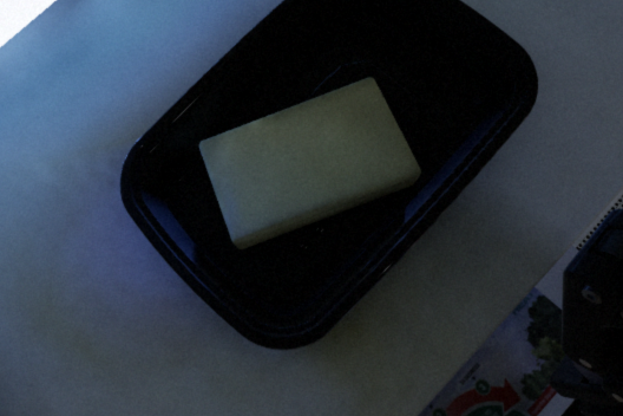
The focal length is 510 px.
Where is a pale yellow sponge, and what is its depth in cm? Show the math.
Location: (312, 170)
Edge pixels: (216, 197), (399, 127)
Size in pixels = √((399 − 216)² + (197 − 127)²) = 196 px
True size ≈ 11.3 cm
Depth = focal length × true size ÷ size in pixels = 510 × 11.3 ÷ 196 = 29.4 cm
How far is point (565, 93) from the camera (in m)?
0.313
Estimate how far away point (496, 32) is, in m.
0.285
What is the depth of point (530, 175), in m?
0.301
